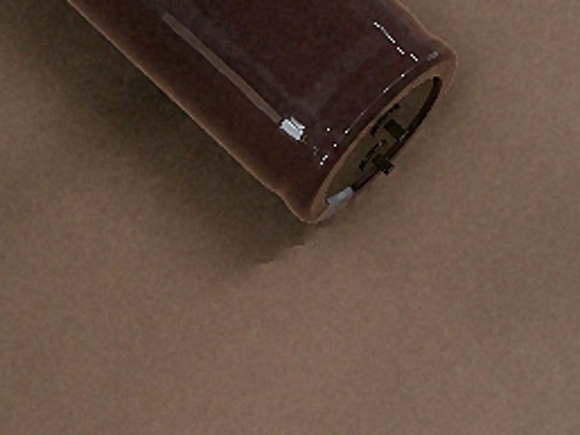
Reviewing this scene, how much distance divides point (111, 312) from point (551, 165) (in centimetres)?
6.8

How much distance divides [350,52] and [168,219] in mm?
38

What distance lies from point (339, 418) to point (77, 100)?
0.192 ft

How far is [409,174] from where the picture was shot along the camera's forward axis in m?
0.172

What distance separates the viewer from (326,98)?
0.471ft

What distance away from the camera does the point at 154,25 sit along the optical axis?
5.97 inches

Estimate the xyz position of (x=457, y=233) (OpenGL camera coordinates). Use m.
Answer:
(0.024, -0.002, -0.169)

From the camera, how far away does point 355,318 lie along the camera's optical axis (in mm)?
162

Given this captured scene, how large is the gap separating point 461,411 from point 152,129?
0.193 ft

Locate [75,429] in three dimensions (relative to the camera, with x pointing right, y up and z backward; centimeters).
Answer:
(-2.7, -2.7, -15.1)

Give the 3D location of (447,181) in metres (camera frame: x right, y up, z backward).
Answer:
(0.023, 0.005, -0.173)

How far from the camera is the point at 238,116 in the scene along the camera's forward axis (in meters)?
0.149

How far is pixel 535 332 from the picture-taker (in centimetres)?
16.4

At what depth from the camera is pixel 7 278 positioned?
0.520 ft

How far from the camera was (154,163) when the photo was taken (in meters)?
0.168

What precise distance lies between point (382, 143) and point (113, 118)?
0.129ft

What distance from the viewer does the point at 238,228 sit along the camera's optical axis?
0.543ft
